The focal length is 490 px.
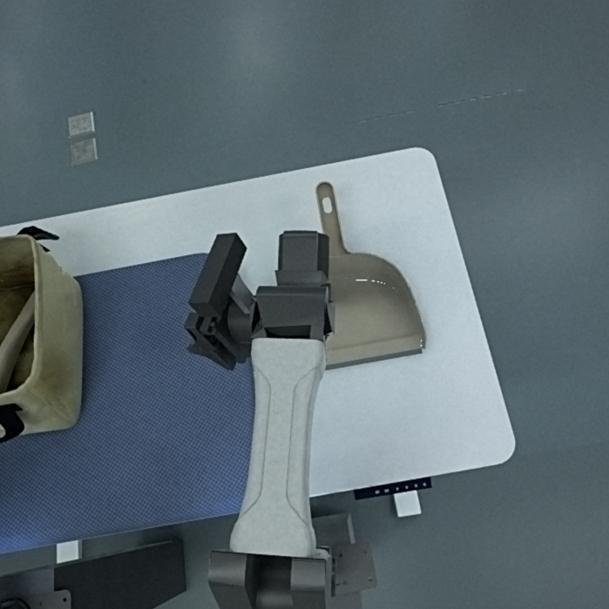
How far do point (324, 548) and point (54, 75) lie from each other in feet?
7.38

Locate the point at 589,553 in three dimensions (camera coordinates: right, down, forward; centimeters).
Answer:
(77.9, 68.2, 128.9)

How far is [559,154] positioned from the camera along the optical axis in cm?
177.2

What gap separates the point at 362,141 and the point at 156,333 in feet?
4.32

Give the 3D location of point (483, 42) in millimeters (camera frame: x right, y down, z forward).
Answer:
(693, -1004, 1993)

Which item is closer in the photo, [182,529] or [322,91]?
[182,529]

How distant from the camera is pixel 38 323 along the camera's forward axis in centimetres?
68.8

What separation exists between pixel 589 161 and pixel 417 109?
629 mm

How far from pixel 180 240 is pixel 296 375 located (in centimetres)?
59.4

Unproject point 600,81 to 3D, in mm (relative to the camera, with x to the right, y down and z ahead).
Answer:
(1082, -807, 1872)

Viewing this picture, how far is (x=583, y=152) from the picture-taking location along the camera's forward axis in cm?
176.6

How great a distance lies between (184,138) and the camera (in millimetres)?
1960

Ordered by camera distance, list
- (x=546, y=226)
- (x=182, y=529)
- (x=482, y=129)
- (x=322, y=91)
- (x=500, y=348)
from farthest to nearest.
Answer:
1. (x=322, y=91)
2. (x=482, y=129)
3. (x=546, y=226)
4. (x=500, y=348)
5. (x=182, y=529)

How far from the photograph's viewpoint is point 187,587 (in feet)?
4.43

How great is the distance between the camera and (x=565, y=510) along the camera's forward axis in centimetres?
133.5

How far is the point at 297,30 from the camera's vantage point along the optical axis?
6.926ft

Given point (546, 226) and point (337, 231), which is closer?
point (337, 231)

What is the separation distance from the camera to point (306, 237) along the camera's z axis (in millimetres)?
517

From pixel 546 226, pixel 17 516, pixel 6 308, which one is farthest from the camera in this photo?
pixel 546 226

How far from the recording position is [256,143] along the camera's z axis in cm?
191.7

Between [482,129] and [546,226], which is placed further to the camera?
[482,129]

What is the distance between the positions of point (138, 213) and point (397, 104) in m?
1.29

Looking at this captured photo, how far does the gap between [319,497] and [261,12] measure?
1.95m
